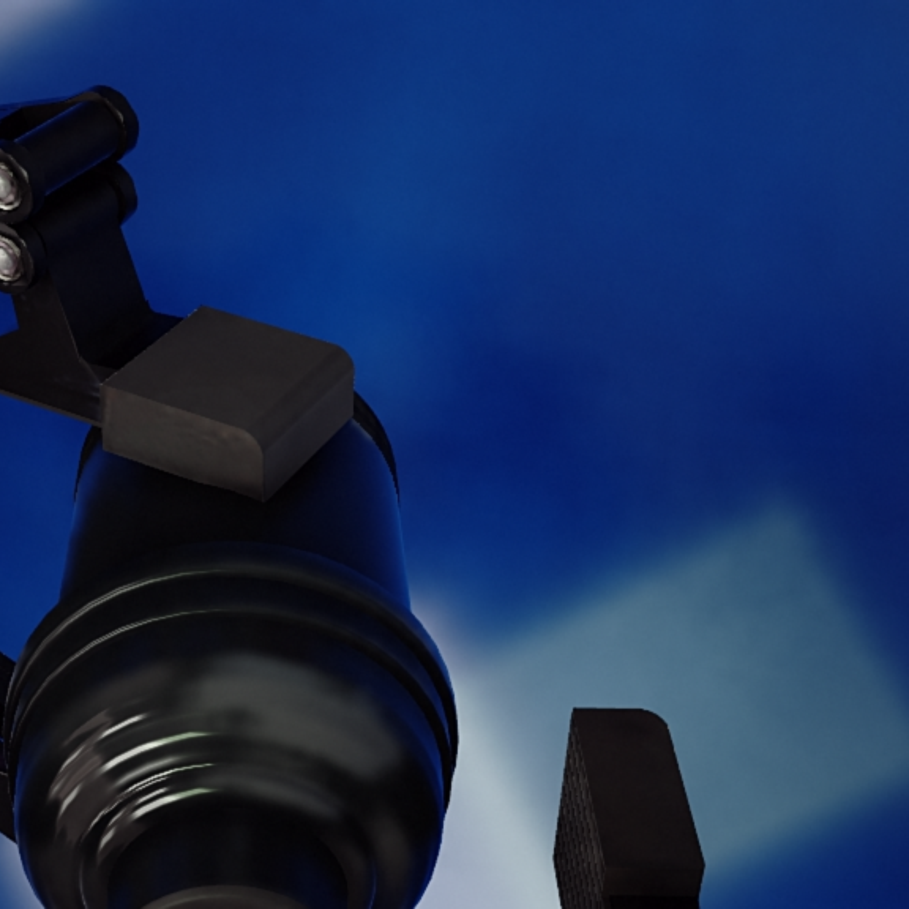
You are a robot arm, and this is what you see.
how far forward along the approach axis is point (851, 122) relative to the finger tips Point (851, 122) is 0.142 metres ahead.
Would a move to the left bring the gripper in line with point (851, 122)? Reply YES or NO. NO
